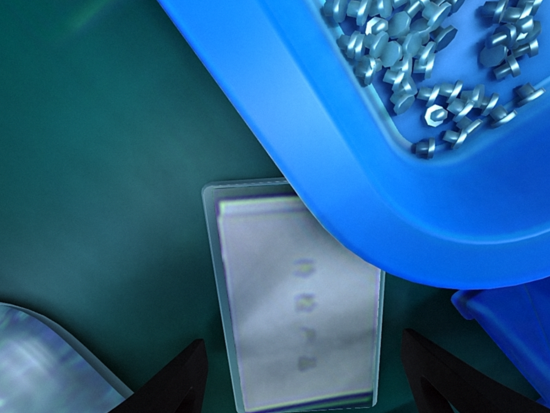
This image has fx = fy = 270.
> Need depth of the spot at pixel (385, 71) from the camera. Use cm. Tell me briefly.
7.3 centimeters or so.
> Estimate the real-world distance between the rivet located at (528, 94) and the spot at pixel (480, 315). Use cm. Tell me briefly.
Just about 6.9 centimeters.
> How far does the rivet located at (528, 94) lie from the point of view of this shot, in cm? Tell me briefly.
Roughly 7.1 centimeters from the viewpoint.
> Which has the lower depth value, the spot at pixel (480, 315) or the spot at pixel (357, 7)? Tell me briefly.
The spot at pixel (357, 7) is nearer the lens.
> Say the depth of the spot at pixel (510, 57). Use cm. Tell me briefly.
Close to 6.7 centimeters.
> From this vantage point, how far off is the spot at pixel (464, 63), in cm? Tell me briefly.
Roughly 7.2 centimeters from the viewpoint.
